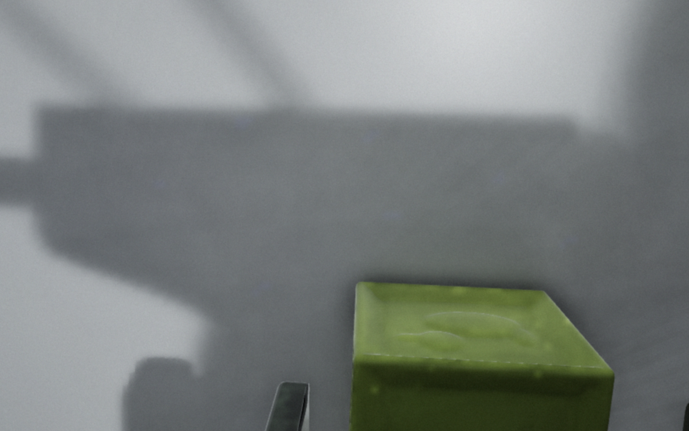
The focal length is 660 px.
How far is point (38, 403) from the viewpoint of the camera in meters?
0.197

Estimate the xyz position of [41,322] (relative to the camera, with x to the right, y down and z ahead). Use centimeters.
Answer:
(-8.8, 3.1, 19.2)

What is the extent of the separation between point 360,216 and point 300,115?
0.106 feet

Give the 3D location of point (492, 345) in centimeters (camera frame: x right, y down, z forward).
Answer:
(3.4, 3.0, 15.2)

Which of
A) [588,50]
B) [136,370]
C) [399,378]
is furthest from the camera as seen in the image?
[136,370]

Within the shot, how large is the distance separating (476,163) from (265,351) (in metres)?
0.081

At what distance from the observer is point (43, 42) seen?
17.6 cm

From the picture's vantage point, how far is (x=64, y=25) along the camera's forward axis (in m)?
0.175

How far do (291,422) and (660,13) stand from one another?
0.138 m

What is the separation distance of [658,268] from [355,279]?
8.5cm

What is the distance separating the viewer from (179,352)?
19.3cm

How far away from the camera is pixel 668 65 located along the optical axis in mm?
174

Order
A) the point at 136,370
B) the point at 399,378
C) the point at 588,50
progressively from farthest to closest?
the point at 136,370 → the point at 588,50 → the point at 399,378

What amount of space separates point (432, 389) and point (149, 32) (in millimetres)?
116

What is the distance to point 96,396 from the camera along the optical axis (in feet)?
0.643

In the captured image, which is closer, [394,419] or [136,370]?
[394,419]

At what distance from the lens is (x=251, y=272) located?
187 mm

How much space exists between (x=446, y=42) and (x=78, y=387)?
14.5 centimetres

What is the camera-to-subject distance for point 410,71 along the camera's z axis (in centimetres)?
17.6

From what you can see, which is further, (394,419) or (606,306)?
(606,306)

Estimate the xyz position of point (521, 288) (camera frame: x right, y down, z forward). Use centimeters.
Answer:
(5.0, 2.1, 18.7)

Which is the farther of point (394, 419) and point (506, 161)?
point (506, 161)

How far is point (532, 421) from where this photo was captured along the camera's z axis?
0.139 metres
